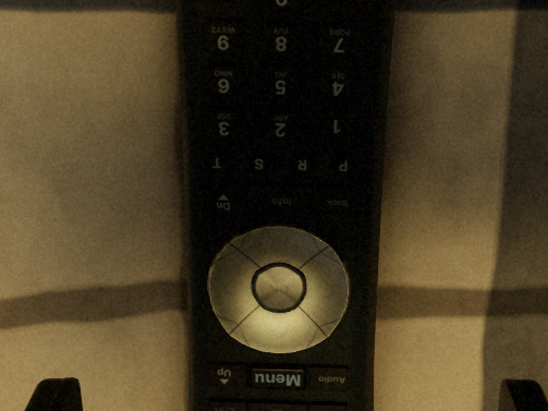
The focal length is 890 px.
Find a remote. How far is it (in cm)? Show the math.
Pixel: (296, 346)
Edges: (185, 226), (380, 226)
Size in pixels = 380 - 185 = 195 px
Real size ≈ 4.6 cm
Distance from the camera = focal length · real size / size in pixels = 890 · 4.6 / 195 = 21.0 cm
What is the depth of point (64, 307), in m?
0.231
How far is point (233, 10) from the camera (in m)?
0.191
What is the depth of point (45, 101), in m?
0.213
